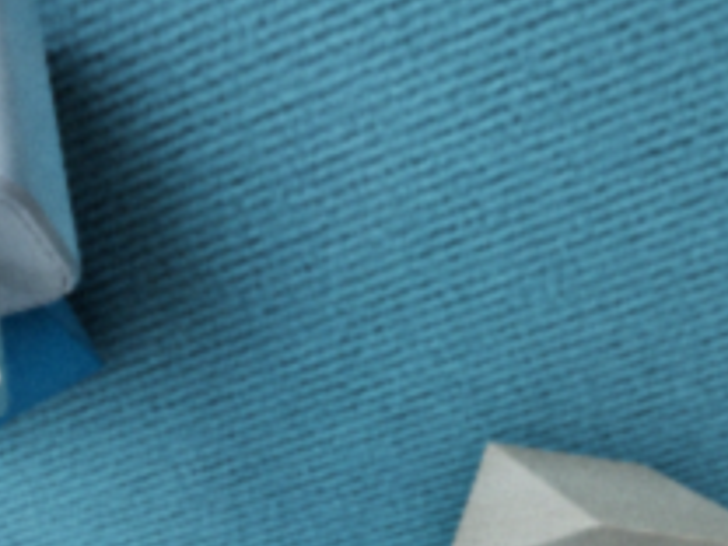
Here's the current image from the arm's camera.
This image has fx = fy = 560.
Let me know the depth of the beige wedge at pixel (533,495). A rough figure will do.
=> 4 in, roughly.
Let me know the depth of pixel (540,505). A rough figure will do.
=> 3 in, roughly.
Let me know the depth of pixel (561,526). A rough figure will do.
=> 3 in, roughly.
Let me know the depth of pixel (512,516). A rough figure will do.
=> 4 in, roughly.
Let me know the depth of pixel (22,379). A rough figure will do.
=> 3 in, roughly.
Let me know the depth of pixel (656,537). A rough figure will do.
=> 3 in, roughly.
